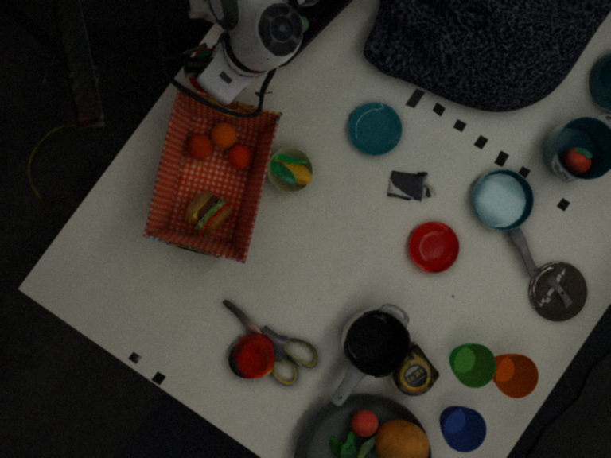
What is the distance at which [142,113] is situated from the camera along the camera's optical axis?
7.185ft

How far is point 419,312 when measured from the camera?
1.452m

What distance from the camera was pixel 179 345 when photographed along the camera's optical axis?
1.417 meters

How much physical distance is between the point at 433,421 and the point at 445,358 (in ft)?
0.393

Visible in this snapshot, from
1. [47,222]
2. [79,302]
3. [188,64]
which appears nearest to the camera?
[188,64]

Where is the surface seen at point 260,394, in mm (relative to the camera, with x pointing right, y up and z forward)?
(-82, -303, 1427)

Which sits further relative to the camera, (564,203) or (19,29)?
(19,29)

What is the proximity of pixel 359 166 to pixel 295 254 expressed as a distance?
203 mm

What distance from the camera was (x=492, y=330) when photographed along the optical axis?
57.59 inches

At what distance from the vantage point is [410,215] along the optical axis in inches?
57.25

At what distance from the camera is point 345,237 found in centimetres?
144.4

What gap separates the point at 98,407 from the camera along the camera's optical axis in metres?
2.168

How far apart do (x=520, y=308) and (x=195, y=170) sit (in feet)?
2.161

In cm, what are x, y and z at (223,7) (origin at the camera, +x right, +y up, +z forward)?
(-11.6, 31.3, 110.1)

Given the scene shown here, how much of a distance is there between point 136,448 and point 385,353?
1029 mm

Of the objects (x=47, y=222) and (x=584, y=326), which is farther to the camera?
(x=47, y=222)

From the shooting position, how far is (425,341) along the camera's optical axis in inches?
57.18

